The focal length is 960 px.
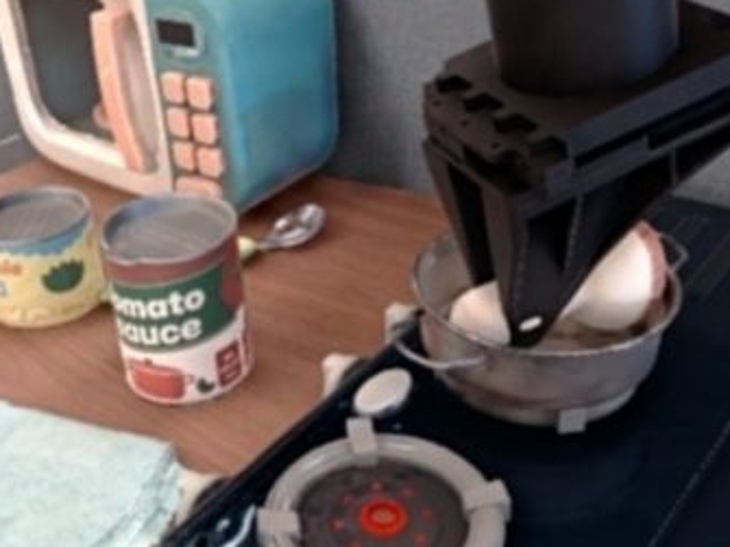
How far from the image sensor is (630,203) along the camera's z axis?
0.347 meters

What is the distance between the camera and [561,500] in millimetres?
337

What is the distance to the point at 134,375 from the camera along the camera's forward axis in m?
0.457

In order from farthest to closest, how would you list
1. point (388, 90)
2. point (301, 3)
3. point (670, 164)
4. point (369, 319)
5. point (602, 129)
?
point (388, 90) > point (301, 3) > point (369, 319) > point (670, 164) > point (602, 129)

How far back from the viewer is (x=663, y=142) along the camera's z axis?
1.048ft

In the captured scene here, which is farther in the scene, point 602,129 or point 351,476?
point 351,476

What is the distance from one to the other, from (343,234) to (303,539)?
0.295 meters

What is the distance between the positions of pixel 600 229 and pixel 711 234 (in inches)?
6.39

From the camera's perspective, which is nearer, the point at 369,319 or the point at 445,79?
the point at 445,79

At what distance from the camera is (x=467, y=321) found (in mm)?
362

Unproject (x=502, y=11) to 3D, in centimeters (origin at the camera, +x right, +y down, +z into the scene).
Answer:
(4.1, -8.1, 30.5)

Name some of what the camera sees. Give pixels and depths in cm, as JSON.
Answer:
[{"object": "tomato sauce can", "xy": [162, 332], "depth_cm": 43.2}]

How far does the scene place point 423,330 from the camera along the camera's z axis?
0.383 meters

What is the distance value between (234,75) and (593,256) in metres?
0.264

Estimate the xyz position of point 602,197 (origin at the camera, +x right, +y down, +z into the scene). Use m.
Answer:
(0.081, -0.026, 0.343)

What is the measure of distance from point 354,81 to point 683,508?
383 millimetres

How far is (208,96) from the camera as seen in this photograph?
550mm

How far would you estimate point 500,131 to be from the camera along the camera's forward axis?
31.2 cm
